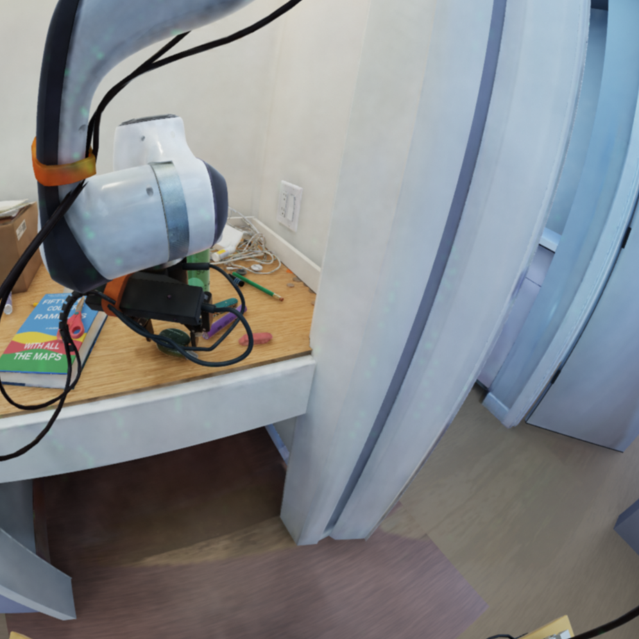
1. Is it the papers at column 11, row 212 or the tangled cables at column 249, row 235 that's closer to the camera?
the papers
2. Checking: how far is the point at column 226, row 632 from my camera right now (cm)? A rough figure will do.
60 centimetres
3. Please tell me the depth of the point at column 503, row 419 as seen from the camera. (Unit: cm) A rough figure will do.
147 centimetres
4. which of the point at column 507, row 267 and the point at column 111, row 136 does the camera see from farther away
the point at column 111, row 136
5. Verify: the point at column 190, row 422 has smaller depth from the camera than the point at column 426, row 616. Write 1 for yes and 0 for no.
1
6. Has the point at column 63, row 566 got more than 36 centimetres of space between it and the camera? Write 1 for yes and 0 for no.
1
